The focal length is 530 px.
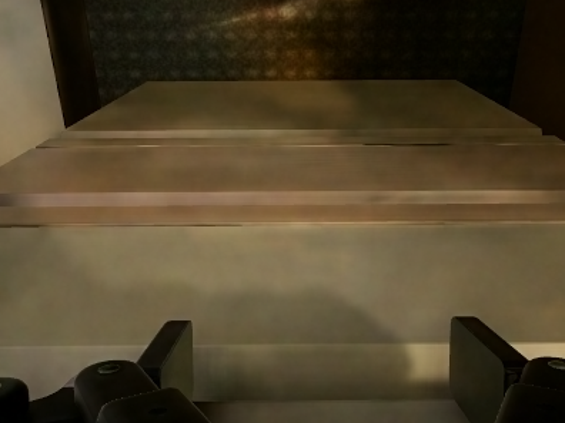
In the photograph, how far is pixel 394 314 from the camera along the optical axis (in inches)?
7.00

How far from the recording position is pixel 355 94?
56.5 cm

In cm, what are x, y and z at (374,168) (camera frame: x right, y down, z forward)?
(5.8, -2.7, 32.8)

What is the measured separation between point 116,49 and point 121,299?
2.070ft

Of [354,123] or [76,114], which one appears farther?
[76,114]

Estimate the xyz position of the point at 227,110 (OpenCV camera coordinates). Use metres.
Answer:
(-0.051, -0.095, 0.498)

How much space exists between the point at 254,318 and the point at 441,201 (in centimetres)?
15.3

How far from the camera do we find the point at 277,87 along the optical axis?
0.613 meters

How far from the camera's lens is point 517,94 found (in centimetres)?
66.1

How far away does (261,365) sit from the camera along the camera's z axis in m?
0.162

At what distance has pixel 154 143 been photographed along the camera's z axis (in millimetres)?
393

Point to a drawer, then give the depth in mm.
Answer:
(150,200), 295 mm

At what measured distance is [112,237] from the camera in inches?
9.50

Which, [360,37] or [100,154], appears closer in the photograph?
[100,154]

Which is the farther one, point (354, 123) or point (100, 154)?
point (354, 123)

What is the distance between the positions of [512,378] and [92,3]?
2.474ft

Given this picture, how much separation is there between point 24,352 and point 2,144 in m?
0.438

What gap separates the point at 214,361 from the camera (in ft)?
0.535
